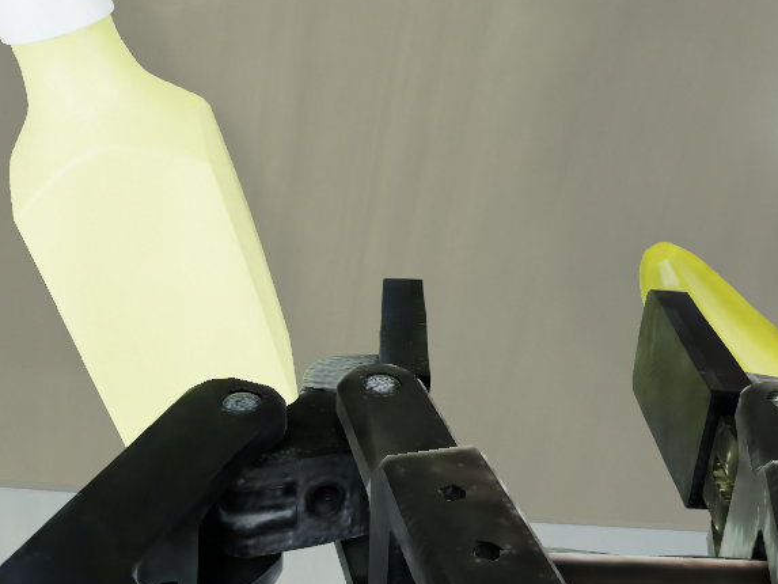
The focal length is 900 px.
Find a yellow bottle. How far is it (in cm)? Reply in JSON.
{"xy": [143, 284], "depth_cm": 22.3}
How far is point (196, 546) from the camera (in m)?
0.102
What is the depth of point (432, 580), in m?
0.083
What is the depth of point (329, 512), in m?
0.122
